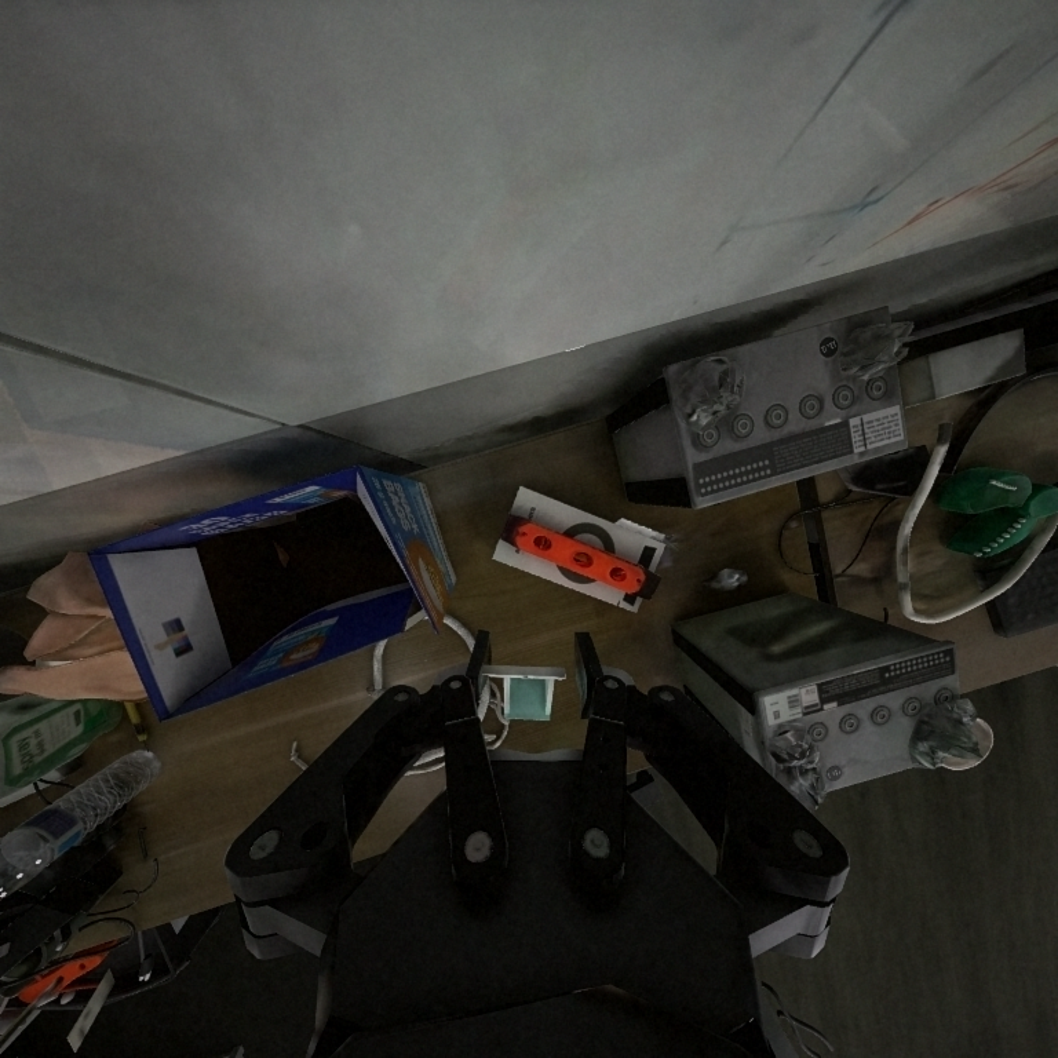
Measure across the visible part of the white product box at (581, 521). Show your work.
Real size ≈ 23.0 cm
Endpoints: (515, 495), (661, 554)
Size in pixels = √((661 - 515)² + (554 - 495)²) = 157 px
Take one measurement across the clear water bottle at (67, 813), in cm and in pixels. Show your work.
Real size ≈ 6.2 cm
Endpoints: (56, 799), (84, 836)
Size in pixels = √((84 - 56)² + (836 - 799)²) = 46 px
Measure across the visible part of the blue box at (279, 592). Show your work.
Real size ≈ 16.1 cm
Endpoints: (250, 497), (304, 670)
Size in pixels = √((304 - 250)² + (670 - 497)²) = 181 px
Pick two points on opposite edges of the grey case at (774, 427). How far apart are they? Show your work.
Real size ≈ 13.9 cm
Endpoints: (751, 343), (789, 481)
Size in pixels = √((789 - 751)² + (481 - 343)²) = 143 px
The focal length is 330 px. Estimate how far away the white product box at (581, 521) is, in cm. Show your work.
Distance = focal length · real size / size in pixels = 330 · 23.0 / 157 = 48.3 cm
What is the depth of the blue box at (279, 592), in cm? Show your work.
Distance = focal length · real size / size in pixels = 330 · 16.1 / 181 = 29.4 cm
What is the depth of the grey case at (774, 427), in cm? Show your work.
Distance = focal length · real size / size in pixels = 330 · 13.9 / 143 = 32.1 cm
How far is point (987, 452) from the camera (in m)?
0.545
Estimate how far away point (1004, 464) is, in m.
0.550
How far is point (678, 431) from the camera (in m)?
0.315
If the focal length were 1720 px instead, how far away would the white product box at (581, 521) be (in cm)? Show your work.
Distance = focal length · real size / size in pixels = 1720 · 23.0 / 157 = 252.0 cm
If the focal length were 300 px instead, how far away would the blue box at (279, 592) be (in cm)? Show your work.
Distance = focal length · real size / size in pixels = 300 · 16.1 / 181 = 26.7 cm
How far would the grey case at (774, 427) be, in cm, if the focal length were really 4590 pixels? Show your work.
Distance = focal length · real size / size in pixels = 4590 · 13.9 / 143 = 446.2 cm
